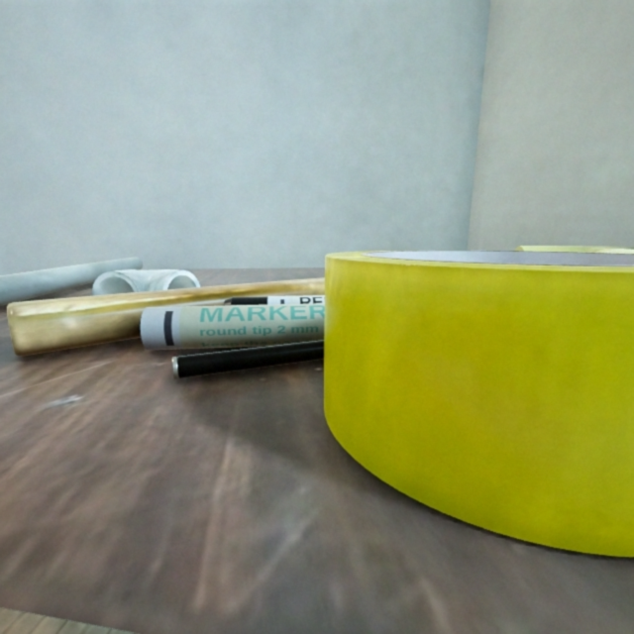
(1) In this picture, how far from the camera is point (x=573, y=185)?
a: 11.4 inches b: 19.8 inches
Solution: b
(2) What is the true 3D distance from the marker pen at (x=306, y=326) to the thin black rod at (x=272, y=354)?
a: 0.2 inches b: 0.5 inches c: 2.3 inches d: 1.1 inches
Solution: d
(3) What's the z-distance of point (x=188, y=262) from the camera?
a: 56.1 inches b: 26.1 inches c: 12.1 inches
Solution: b
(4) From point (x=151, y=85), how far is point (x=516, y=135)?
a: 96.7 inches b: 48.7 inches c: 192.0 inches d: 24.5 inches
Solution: d
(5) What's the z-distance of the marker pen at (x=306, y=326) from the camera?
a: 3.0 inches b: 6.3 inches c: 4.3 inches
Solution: b
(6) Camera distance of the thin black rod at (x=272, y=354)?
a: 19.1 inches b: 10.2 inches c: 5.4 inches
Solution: c
